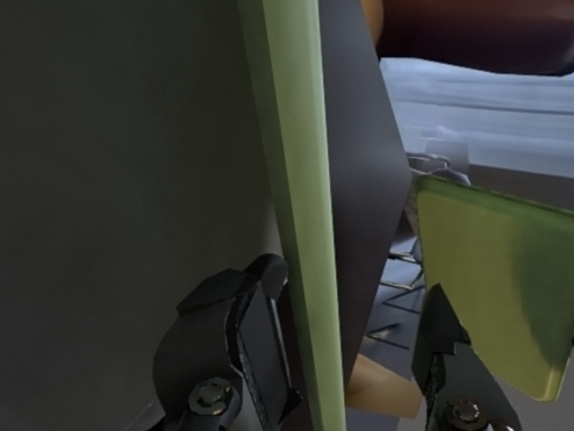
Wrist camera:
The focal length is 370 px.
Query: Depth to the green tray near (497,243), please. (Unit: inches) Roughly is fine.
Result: 14 in
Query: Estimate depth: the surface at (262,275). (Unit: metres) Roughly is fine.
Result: 0.10 m
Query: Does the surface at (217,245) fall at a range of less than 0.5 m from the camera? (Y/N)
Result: Y
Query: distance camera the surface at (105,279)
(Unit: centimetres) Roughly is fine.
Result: 19 cm
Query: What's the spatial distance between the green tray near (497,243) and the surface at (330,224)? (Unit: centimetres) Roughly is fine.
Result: 33 cm
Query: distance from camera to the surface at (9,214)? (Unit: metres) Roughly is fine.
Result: 0.16 m
